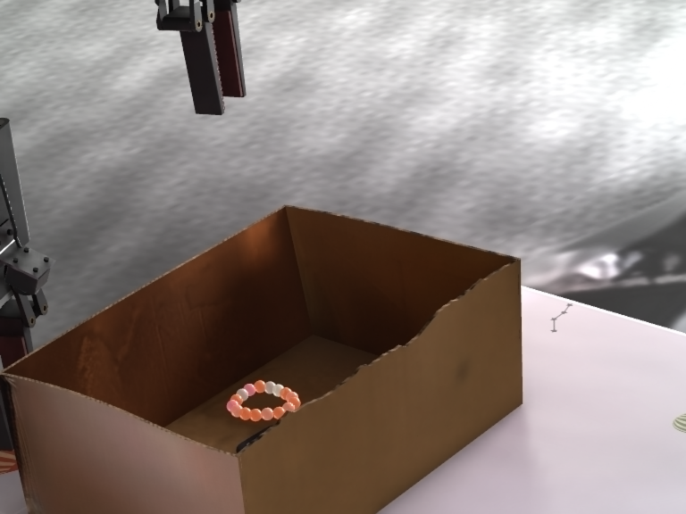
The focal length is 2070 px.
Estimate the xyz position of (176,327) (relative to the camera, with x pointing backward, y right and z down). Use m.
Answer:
(-1.533, -0.123, 0.053)

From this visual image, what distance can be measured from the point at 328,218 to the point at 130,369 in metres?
0.195

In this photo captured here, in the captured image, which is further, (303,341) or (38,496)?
(303,341)

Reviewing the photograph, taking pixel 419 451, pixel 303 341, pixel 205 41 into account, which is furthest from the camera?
pixel 303 341

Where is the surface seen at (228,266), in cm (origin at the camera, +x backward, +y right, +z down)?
(-156.3, -8.7, 0.7)

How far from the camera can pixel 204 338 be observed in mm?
1557

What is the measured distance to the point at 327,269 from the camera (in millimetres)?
1602

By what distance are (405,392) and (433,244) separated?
15.9 centimetres

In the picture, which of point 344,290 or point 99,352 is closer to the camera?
point 99,352

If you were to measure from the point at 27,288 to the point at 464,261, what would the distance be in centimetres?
31.4

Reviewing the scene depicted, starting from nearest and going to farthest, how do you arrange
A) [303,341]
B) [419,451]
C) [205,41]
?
[419,451] < [205,41] < [303,341]

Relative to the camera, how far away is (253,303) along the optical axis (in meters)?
1.591

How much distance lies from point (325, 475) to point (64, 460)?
18.4cm

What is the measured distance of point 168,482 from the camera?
1.328m

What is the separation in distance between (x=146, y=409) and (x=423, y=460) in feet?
0.729

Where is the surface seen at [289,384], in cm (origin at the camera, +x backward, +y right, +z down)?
(-157.8, -4.1, 9.7)

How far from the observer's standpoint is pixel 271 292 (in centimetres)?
160.5

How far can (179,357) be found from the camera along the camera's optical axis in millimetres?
1540

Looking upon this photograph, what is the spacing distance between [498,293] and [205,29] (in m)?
0.295

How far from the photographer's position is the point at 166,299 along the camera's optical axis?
1.520 metres

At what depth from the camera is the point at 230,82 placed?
158.8 cm

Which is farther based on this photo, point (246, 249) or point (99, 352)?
point (246, 249)

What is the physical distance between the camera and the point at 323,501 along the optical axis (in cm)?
135.1
